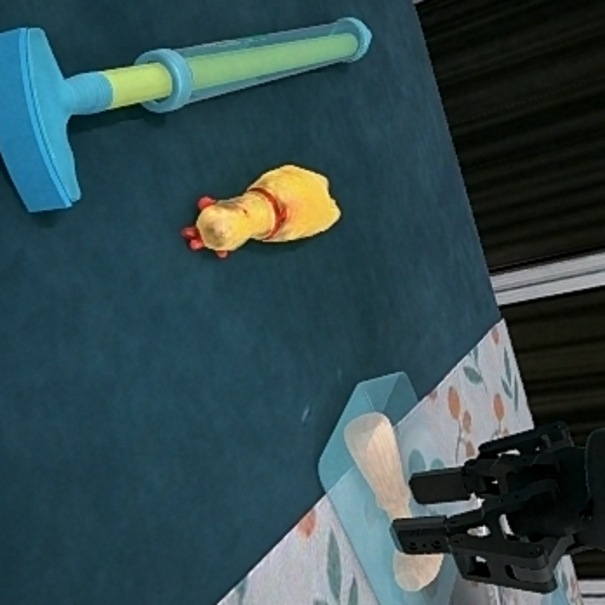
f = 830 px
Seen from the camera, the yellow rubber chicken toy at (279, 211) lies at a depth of 46.8 cm.
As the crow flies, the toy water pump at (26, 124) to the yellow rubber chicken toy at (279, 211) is 17.3 cm.
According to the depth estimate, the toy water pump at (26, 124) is 32.4 cm from the camera.
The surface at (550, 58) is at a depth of 119.7 cm.
